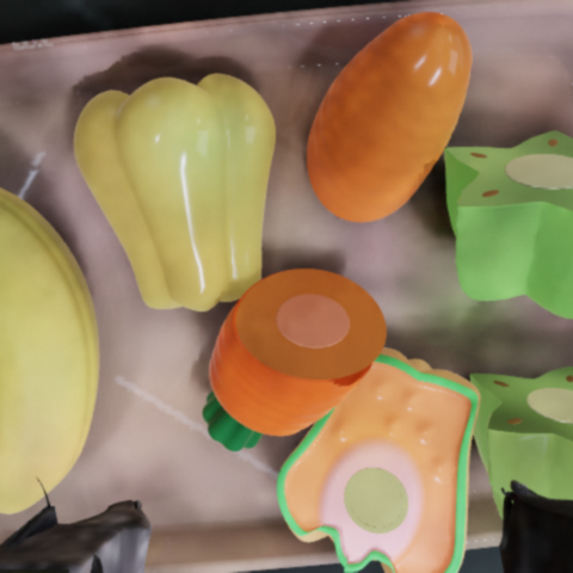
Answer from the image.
- Q: in the gripper's own frame, how should the end effector translate to align with the light green toy fruit at (555, 216)? (in inches)
- right 2.1 inches; up 1.5 inches
- Need the left-right offset of the yellow banana at (35, 314) wrt the fingertips. (in inches)
- left 2.3 inches
- In the image from the wrist camera, what shift lines the gripper up on the point at (509, 216)? (in inches)
- right 1.8 inches; up 1.5 inches
- From fingertips to the yellow toy pepper at (177, 201), what's the distance? (in inches)
- 2.9 inches
- How far left/right must the TCP travel to sit in line with the point at (216, 234)? (in inches)
- left 0.7 inches
- Give the along-axis distance from the fingertip plane to the light green toy fruit at (555, 216). (in inches)
- 1.7 inches
- In the wrist cam, what up/down offset separates the end effector's pointing axis from the orange toy food at (313, 340)? (in inches)
- up 0.4 inches
- how far is the yellow banana at (35, 314) in front of gripper along the direction its pointing
(in inches)
- 2.0 inches
